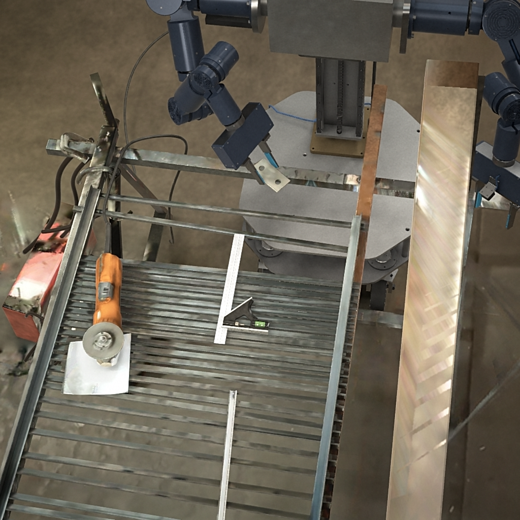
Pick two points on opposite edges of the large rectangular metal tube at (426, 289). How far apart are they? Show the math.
Real size ≈ 9.9 cm
Endpoints: (406, 288), (460, 293)
Size in pixels = √((460 − 406)² + (293 − 288)²) = 54 px
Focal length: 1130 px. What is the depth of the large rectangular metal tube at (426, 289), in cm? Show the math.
Depth = focal length × real size ÷ size in pixels = 1130 × 9.9 ÷ 54 = 207.2 cm
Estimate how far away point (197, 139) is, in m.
4.019
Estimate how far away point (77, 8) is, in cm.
437.3
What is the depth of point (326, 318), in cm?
264.1
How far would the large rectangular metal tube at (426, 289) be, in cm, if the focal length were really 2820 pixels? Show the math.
Depth = focal length × real size ÷ size in pixels = 2820 × 9.9 ÷ 54 = 517.0 cm
